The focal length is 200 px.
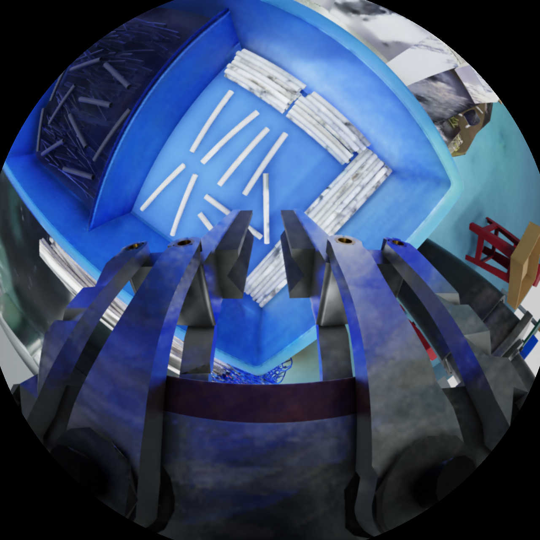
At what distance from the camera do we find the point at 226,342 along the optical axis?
138mm

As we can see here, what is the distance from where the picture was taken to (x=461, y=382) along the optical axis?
15.0 centimetres

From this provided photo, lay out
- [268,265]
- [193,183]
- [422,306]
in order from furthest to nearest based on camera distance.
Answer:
[422,306]
[268,265]
[193,183]

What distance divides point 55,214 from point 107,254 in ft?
0.209

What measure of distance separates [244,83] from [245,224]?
0.417ft

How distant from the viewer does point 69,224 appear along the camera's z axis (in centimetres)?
9.2

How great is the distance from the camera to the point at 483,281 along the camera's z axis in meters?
0.195

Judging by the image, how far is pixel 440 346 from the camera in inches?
8.56

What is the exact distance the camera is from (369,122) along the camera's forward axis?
3.79 inches

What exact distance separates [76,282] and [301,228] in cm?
22.9

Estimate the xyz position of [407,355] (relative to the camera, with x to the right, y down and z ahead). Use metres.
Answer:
(0.016, 0.010, 0.018)

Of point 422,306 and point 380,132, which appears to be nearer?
point 380,132

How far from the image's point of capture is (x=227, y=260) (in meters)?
0.063

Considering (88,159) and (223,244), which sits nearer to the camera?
(223,244)

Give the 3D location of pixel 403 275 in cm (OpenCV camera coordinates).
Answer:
(3.3, 0.1, 4.1)

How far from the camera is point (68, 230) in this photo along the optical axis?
0.291 feet

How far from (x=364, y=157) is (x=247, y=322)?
6.93 inches
